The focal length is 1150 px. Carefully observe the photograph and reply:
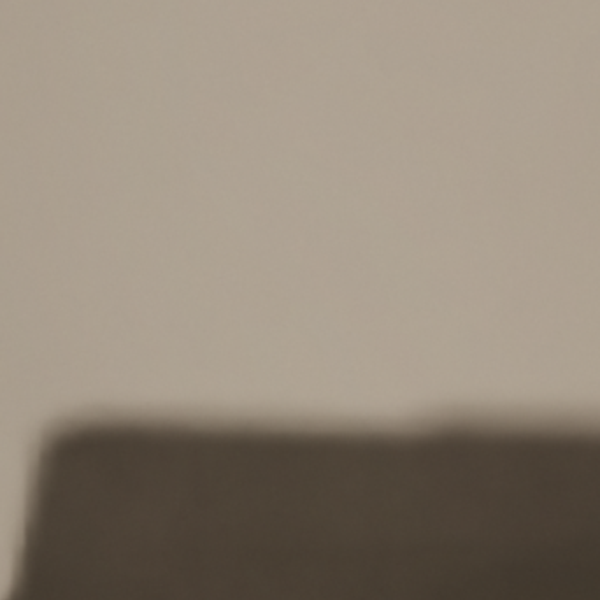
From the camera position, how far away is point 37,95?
111 millimetres

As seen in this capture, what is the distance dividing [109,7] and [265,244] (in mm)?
26

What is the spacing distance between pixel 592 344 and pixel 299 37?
0.038 meters

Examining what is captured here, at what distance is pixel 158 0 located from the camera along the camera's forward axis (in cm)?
10.7

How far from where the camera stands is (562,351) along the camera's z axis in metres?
0.105

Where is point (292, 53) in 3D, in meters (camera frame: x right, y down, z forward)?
(-0.001, -0.022, 0.106)

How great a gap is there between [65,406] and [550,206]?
51mm

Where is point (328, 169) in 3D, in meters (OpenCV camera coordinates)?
(0.003, -0.012, 0.106)

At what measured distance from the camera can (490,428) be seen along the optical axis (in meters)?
0.107

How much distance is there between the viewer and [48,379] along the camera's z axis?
4.52 inches

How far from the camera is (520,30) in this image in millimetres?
102

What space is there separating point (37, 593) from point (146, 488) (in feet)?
0.058

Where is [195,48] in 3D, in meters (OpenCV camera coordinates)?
(-0.010, -0.023, 0.107)

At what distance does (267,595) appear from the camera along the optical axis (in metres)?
0.113

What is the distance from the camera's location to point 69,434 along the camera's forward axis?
0.378 feet

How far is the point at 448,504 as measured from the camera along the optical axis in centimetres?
10.8
